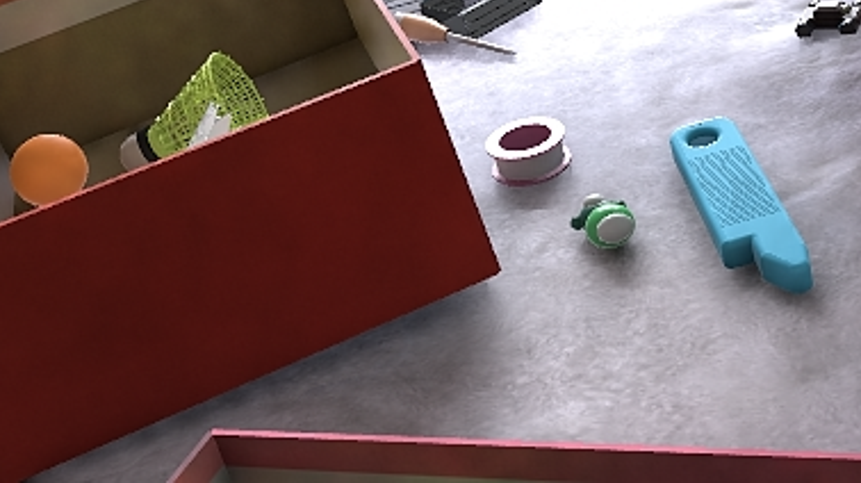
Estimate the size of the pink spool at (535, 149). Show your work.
Actual size ≈ 3.6 cm
Endpoints: (494, 160), (562, 143)
Size in pixels = √((562 − 494)² + (160 − 143)²) = 70 px
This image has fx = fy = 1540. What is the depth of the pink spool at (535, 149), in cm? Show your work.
Distance from the camera = focal length × actual size ÷ size in pixels = 1540 × 3.6 ÷ 70 = 79.2 cm
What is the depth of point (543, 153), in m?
0.78
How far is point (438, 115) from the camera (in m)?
0.65
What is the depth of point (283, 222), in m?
0.64
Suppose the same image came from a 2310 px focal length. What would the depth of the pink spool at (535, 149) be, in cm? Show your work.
Distance from the camera = focal length × actual size ÷ size in pixels = 2310 × 3.6 ÷ 70 = 118.8 cm
